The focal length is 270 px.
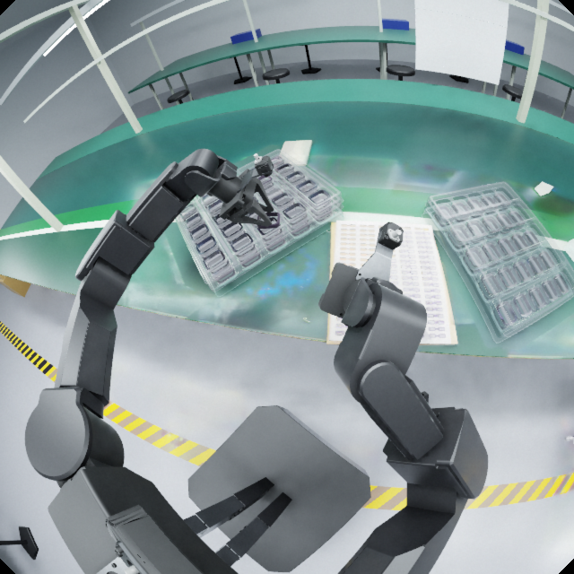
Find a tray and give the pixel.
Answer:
[429,221]

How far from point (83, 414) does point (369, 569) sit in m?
0.387

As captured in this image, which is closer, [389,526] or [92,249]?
[389,526]

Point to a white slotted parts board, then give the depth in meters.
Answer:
(446, 308), 0.497 meters

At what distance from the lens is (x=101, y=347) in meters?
0.358

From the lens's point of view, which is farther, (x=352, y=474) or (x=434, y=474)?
(x=352, y=474)

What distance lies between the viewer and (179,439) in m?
1.258

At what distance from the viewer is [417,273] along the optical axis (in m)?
0.550

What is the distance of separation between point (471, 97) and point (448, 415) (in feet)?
5.204

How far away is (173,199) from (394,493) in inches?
55.67

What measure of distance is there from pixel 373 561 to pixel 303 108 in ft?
4.703

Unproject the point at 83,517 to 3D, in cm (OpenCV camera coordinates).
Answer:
(-21.6, 24.6, 15.5)

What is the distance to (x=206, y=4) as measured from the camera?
68.8 cm

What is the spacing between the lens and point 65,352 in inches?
12.64

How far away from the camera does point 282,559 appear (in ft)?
2.298

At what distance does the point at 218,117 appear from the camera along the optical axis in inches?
47.23

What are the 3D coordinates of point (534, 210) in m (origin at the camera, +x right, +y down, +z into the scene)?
(0.766, -0.238, 0.574)

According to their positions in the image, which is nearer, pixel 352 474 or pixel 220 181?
pixel 220 181

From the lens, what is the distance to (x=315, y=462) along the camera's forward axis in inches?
35.70
